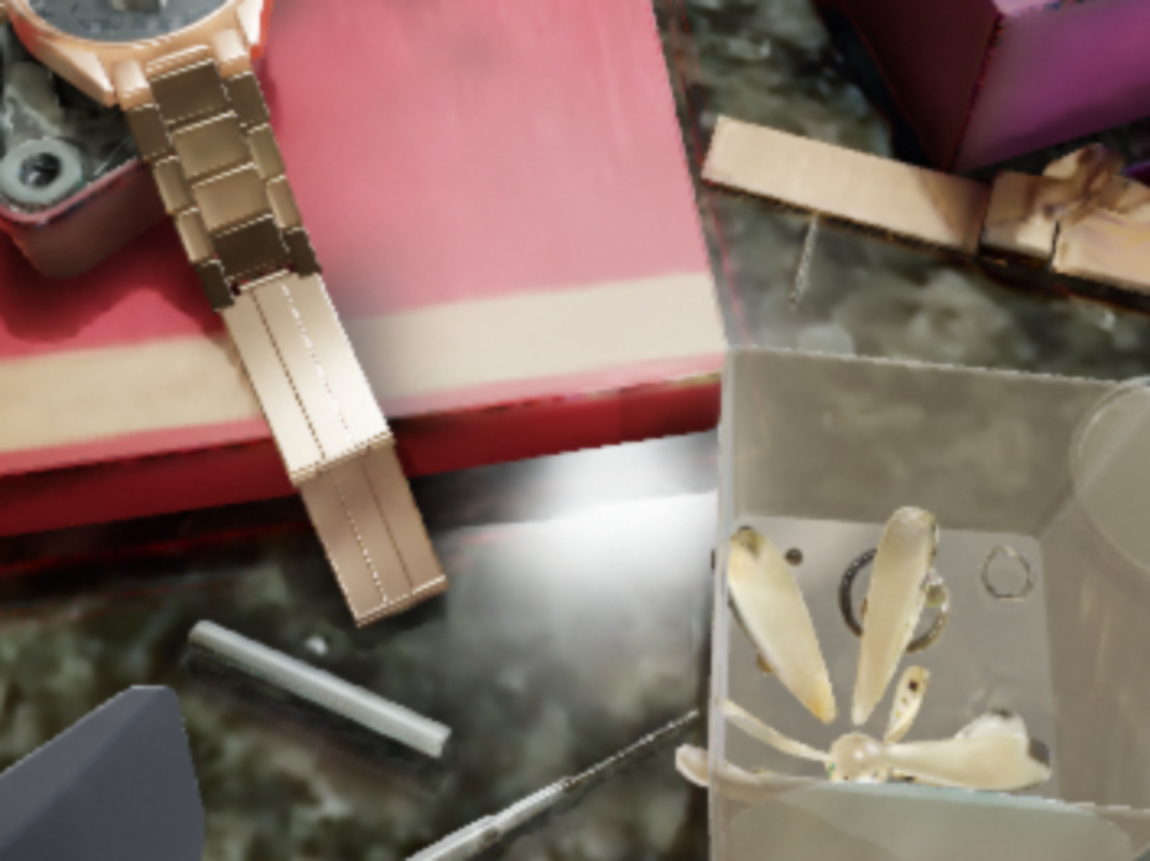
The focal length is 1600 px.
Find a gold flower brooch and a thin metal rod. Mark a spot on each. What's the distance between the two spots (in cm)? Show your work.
Gold flower brooch: pixel (1021, 765), depth ~ 22.5 cm
Thin metal rod: pixel (277, 674), depth ~ 23.9 cm
Gap in the image plane ~ 10.8 cm
Depth gap = 23.9 - 22.5 = 1.4 cm
Distance = sqrt(gap in the image plane**2 + depth gap**2) = sqrt(10.8**2 + 1.4**2) = 10.9 cm
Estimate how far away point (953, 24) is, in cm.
28.2
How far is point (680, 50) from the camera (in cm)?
31.7
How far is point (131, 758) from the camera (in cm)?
10.1
